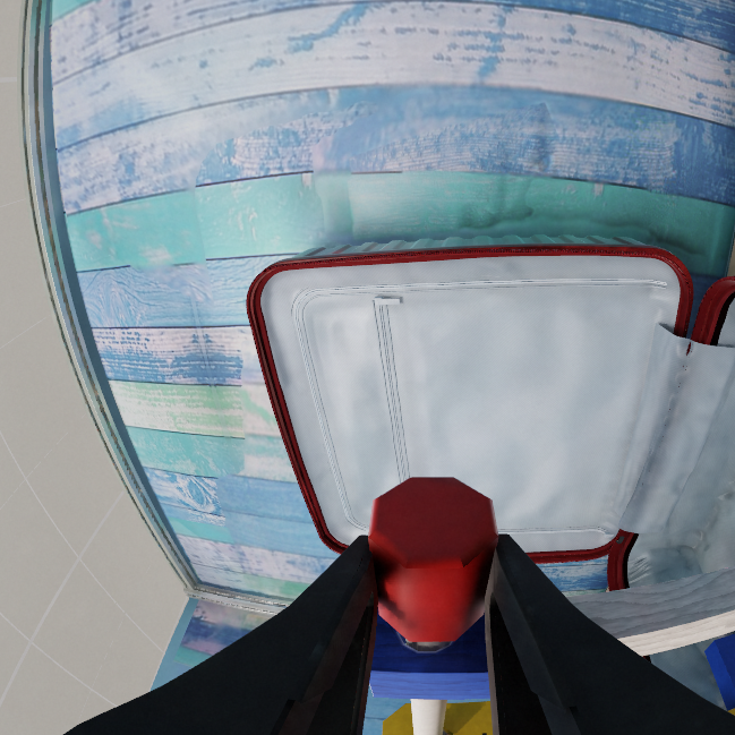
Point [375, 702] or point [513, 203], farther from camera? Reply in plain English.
I'd go with point [375, 702].

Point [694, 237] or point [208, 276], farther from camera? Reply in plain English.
I'd go with point [208, 276].

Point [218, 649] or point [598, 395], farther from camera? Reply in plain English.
I'd go with point [218, 649].

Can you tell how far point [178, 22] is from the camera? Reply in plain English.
360 millimeters or so.

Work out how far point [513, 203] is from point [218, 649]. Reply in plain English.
Roughly 997 millimeters.

